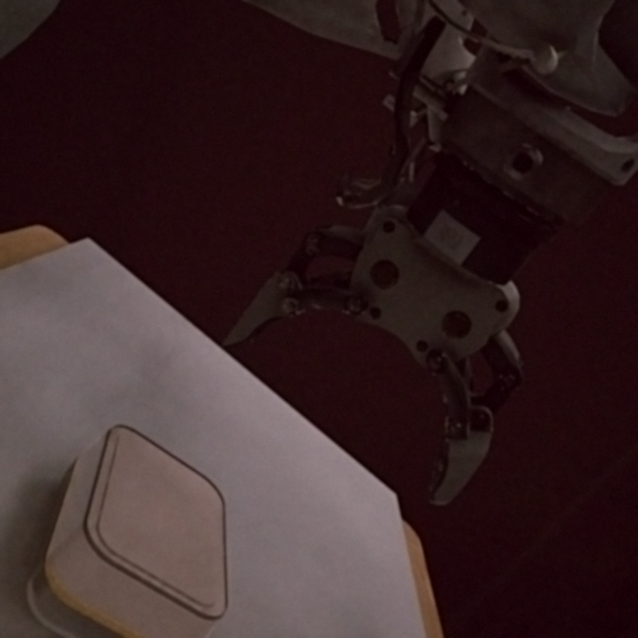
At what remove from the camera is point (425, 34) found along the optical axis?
26.1 centimetres

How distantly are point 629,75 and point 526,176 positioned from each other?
58mm

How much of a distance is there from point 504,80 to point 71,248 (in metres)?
0.619

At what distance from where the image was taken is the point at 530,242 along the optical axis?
0.311 m

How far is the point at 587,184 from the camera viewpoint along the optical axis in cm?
29.1

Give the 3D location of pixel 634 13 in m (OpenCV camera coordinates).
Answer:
(0.114, -0.111, 0.266)

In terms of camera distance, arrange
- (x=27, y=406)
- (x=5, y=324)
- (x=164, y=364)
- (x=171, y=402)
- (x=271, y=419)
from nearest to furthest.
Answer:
(x=27, y=406) → (x=5, y=324) → (x=171, y=402) → (x=164, y=364) → (x=271, y=419)

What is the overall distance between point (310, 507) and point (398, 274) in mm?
435

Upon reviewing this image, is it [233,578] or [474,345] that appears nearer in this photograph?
[474,345]

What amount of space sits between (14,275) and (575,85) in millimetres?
522

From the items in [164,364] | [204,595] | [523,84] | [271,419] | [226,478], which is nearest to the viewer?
[523,84]

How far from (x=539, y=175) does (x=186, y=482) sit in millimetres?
283

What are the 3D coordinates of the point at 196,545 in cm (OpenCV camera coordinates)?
(-6.7, 12.5, 40.5)

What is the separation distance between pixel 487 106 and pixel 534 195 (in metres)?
0.040

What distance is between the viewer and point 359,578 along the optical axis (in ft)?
2.175

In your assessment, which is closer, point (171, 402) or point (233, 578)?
point (233, 578)

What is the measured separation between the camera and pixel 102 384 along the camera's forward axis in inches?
23.73

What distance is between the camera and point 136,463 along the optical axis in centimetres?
42.8

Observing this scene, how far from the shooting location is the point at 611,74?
26.8 cm

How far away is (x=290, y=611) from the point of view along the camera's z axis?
0.535 meters

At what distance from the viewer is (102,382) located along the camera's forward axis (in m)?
0.606

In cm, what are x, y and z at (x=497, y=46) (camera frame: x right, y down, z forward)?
(5.7, -8.7, 23.4)

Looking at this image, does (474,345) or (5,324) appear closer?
(474,345)
